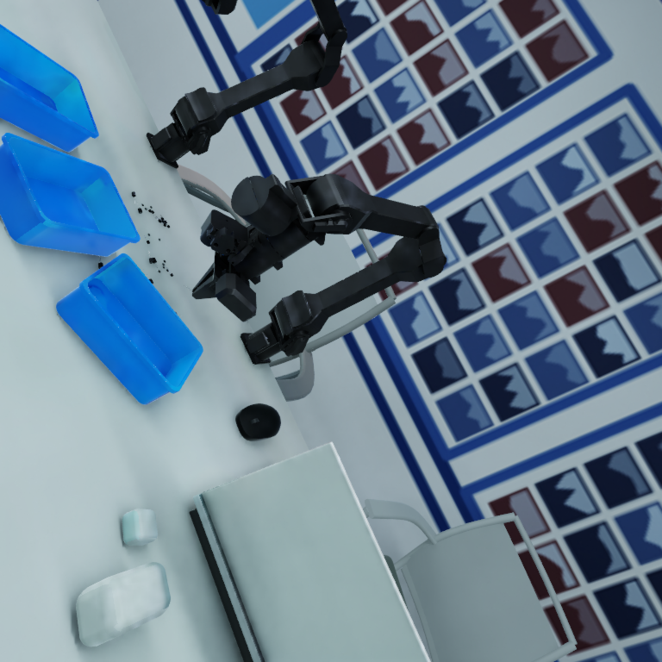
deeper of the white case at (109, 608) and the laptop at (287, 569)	The laptop.
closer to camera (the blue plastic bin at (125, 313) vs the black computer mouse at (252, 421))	The blue plastic bin.
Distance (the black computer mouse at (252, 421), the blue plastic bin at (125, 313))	25.4 centimeters.
